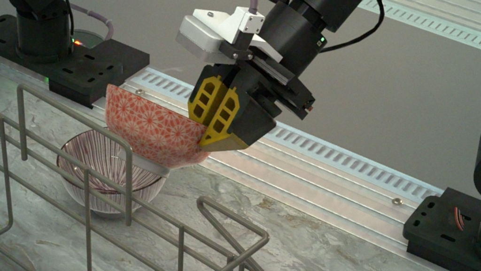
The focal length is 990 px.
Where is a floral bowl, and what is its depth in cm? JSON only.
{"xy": [161, 131], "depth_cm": 85.3}
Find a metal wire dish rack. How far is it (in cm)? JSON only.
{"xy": [244, 257], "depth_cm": 62.9}
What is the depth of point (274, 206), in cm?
104.9
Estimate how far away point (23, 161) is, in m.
1.086
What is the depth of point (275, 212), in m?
1.040
